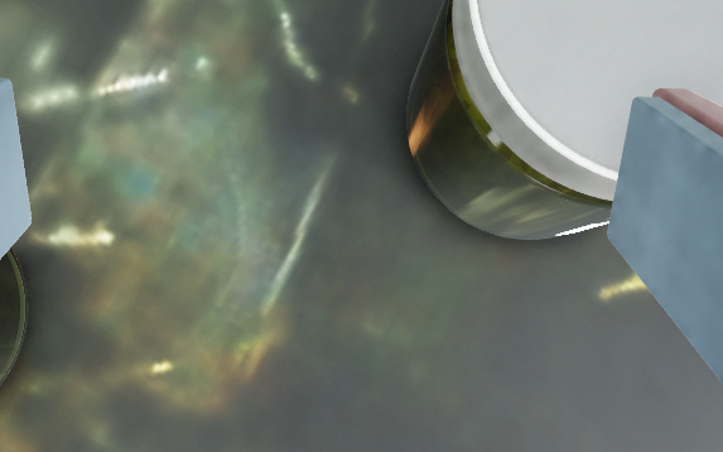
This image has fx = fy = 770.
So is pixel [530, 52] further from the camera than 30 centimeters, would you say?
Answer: no
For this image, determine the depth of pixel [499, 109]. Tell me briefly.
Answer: 14.7 centimeters, roughly.
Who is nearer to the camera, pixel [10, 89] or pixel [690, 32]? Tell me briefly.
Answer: Should be pixel [10, 89].
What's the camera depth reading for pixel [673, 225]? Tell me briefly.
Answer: Close to 8.4 centimeters.
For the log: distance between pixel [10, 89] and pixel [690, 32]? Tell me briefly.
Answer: Just about 11.6 centimeters.
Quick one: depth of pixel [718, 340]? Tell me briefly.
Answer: About 7.4 centimeters.
